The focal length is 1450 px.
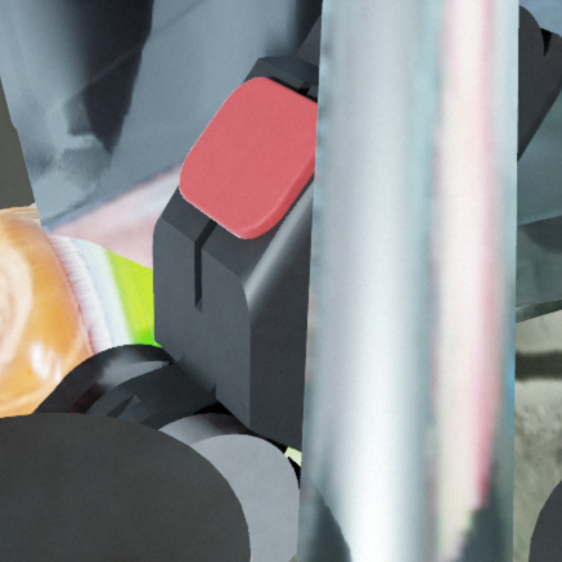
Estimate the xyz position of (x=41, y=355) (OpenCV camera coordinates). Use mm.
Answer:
(-160, 50, 998)

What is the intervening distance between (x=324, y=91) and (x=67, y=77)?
1.824 feet

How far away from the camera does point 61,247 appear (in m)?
1.031

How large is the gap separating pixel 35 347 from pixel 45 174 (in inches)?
13.10

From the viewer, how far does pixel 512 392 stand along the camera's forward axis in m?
0.085

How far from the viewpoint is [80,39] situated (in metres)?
0.605

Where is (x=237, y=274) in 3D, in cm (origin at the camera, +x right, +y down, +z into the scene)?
(-0.7, -0.1, 24.7)

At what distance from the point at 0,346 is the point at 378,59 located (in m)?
0.947

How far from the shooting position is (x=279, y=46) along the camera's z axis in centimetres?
44.3

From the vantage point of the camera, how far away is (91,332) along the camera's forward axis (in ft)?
3.302

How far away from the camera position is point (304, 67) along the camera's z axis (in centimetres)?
27.0

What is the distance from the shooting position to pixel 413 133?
83 mm

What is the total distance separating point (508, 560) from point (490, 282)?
0.016m

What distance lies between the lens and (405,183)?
0.082 metres

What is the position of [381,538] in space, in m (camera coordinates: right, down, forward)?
(0.006, 0.014, 0.080)

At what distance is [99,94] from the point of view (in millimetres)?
592
